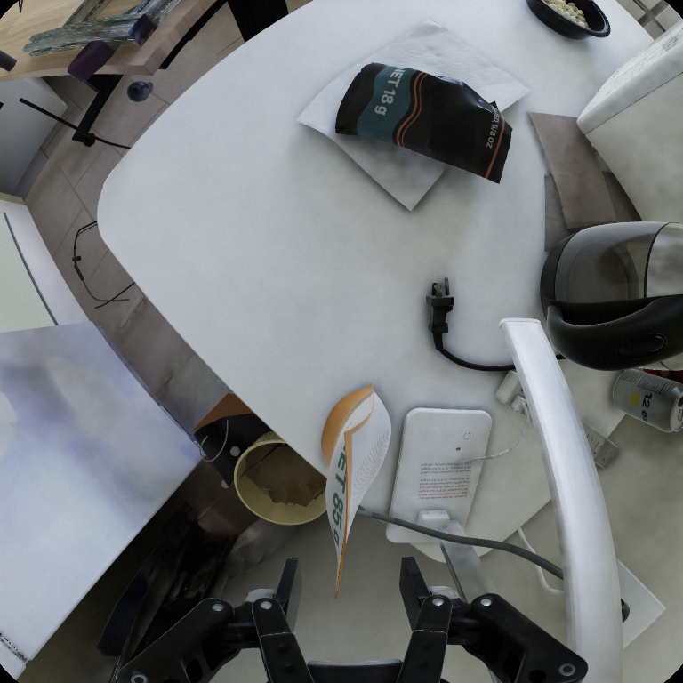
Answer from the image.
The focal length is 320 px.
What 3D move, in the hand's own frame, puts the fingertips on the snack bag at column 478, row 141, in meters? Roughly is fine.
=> 0.13 meters right / 0.32 meters up / 0.09 meters forward
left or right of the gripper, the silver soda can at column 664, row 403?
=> right
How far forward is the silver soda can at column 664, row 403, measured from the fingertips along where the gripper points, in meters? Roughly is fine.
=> 0.10 meters
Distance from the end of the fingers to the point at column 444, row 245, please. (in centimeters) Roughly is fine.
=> 32 centimeters
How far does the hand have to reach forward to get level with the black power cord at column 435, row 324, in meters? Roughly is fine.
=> 0.18 meters
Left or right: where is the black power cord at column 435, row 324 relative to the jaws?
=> right
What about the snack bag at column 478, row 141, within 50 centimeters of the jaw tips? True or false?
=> true
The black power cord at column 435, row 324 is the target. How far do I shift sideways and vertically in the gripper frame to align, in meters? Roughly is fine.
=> 0.09 meters right / 0.15 meters up
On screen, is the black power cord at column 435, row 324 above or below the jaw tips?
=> above
